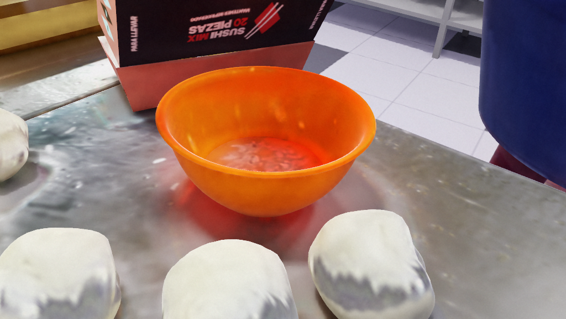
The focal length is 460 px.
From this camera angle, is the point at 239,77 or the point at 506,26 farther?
the point at 506,26

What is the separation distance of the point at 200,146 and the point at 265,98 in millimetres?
76

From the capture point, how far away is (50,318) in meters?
0.23

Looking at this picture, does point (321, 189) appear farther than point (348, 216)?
Yes

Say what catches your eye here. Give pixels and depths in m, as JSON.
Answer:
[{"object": "orange bowl", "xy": [246, 144], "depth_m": 0.409}, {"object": "rice ball", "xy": [378, 264], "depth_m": 0.254}]

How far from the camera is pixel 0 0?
0.46 metres

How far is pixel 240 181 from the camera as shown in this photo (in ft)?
0.97

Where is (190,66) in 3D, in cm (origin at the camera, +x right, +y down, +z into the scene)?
(-9.4, -9.4, 47.2)

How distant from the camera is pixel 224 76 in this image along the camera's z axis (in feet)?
1.32

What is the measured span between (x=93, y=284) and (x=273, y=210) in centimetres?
12.7

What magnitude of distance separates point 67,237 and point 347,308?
0.16 meters

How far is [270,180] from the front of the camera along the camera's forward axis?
292 millimetres

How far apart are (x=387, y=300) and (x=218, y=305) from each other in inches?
3.59

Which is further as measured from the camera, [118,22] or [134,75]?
[134,75]

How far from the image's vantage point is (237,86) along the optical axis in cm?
41.1

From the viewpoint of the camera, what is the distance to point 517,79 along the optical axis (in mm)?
560

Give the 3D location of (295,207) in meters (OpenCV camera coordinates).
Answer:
(0.009, 0.034, 0.329)

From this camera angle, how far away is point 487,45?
0.62m
